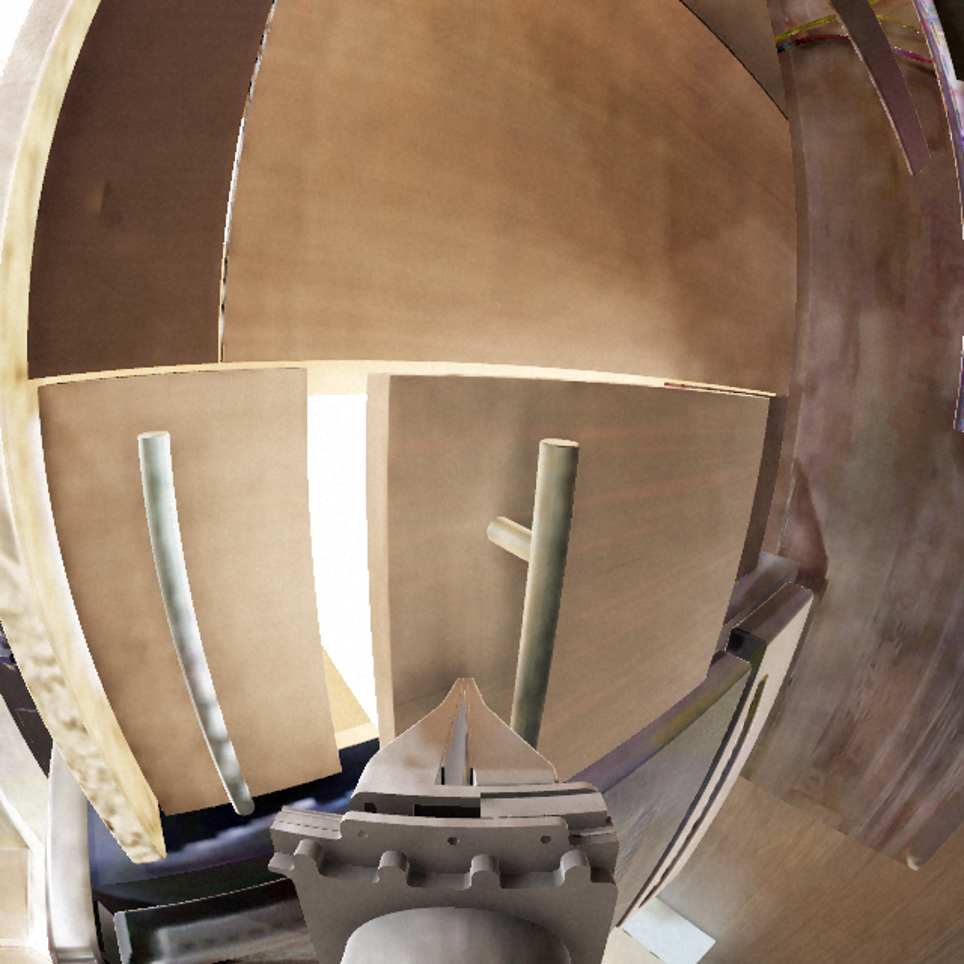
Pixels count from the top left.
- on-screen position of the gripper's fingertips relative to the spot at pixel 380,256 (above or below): below
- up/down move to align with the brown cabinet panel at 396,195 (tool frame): up: 22.1 centimeters
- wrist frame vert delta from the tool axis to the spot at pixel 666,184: up: 32.3 centimeters
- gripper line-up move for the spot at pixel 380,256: left: 4.1 centimeters and up: 18.9 centimeters
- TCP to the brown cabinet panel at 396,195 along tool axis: 0.6 centimeters
